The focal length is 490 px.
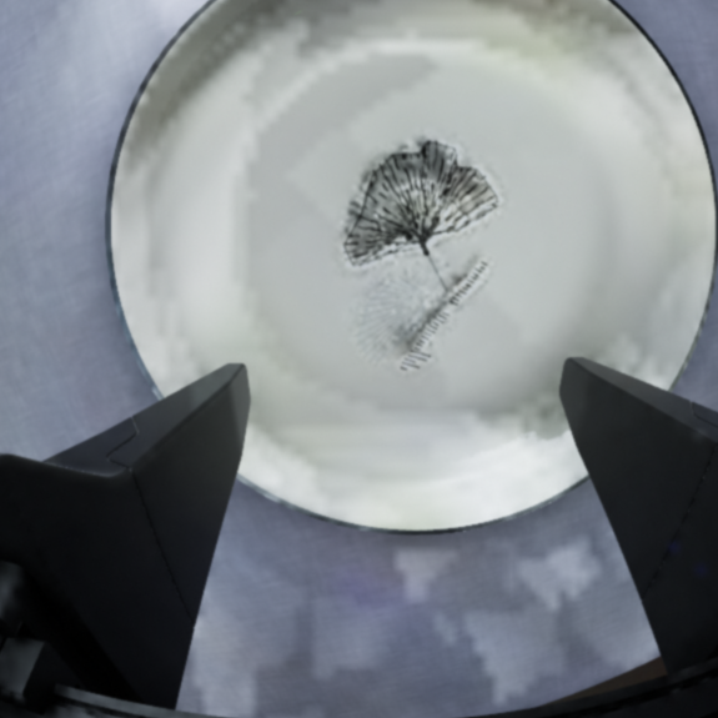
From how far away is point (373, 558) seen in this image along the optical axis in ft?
0.591

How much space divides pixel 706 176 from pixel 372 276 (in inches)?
4.28

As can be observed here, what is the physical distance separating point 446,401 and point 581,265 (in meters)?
0.062

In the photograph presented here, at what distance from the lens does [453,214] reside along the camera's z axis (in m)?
0.142

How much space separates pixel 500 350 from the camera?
0.152 meters

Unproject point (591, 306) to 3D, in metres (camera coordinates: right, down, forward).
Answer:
(0.075, -0.016, 0.146)

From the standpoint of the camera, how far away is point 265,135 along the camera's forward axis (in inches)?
5.27

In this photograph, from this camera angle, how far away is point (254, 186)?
0.138 meters

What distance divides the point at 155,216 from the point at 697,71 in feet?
0.650

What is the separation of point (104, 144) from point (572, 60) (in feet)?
0.508

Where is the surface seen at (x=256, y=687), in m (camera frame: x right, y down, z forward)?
(-0.051, 0.161, 0.202)

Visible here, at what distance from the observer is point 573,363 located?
0.338 feet

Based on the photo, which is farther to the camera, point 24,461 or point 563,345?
point 563,345

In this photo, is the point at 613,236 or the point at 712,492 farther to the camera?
the point at 613,236

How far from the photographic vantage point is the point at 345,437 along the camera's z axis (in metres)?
0.153

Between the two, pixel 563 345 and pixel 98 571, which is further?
pixel 563 345

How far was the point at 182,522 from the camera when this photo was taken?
0.074 m
